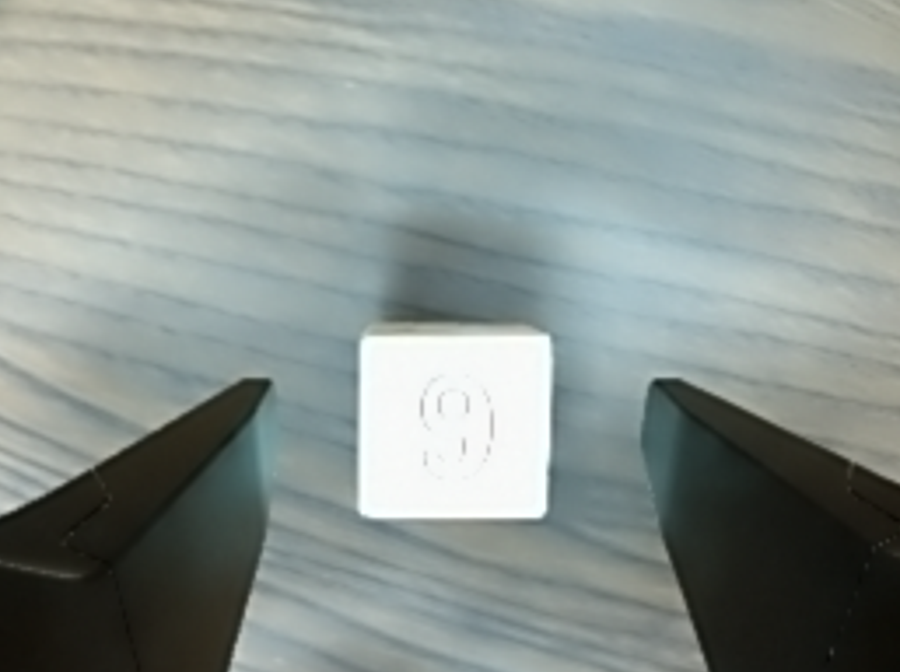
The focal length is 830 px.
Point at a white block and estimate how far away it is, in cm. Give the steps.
Position in the image: (460, 439)
Edge pixels: (457, 326), (457, 517)
Span in pixels = 517 - 326 = 191 px
Physical span ≈ 3.1 cm
Distance = focal length * physical span / span in pixels = 830 * 3.1 / 191 = 13.5 cm
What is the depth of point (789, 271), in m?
0.16
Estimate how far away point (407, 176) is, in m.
0.16
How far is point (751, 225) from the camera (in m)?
0.16
